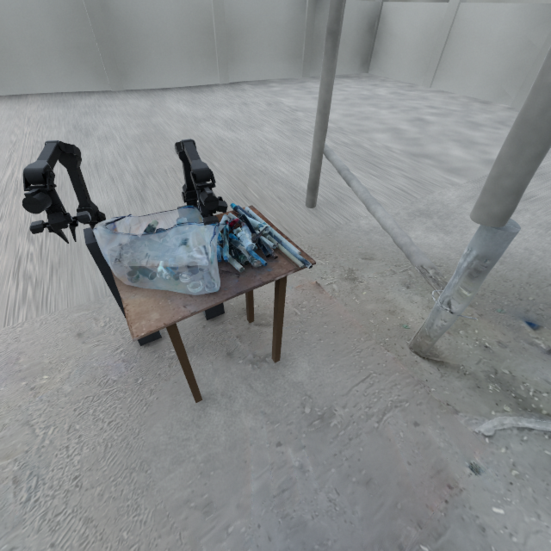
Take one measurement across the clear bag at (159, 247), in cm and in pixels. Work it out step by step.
Physical size ≈ 45.6 cm
Endpoints: (97, 242), (216, 252)
Size in pixels = √((216 - 97)² + (252 - 242)²) = 119 px
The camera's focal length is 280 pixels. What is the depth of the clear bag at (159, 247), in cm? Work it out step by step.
Depth = focal length × physical size / size in pixels = 280 × 45.6 / 119 = 107.3 cm
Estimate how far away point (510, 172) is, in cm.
103.4
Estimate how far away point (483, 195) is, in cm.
114.5
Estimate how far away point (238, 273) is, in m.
1.179
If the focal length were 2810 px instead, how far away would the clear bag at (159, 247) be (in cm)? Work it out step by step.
Depth = focal length × physical size / size in pixels = 2810 × 45.6 / 119 = 1076.8 cm
